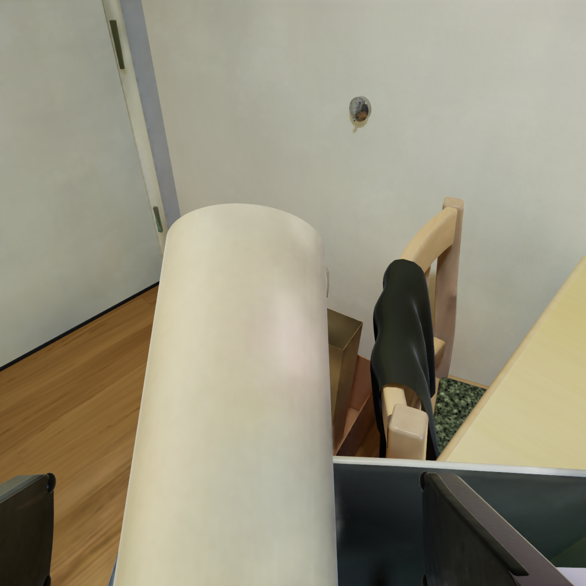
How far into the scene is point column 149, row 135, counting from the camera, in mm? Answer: Close to 1544 mm.
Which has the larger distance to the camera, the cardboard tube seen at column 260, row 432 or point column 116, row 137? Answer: Point column 116, row 137, I'd say.
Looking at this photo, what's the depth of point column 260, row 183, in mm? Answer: Somewhere near 1351 mm.
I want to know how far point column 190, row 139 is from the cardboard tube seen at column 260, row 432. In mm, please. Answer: I'd say 1553 mm.
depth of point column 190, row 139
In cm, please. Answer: Roughly 149.8 cm from the viewpoint.
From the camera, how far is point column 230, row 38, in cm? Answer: The depth is 115.0 cm.
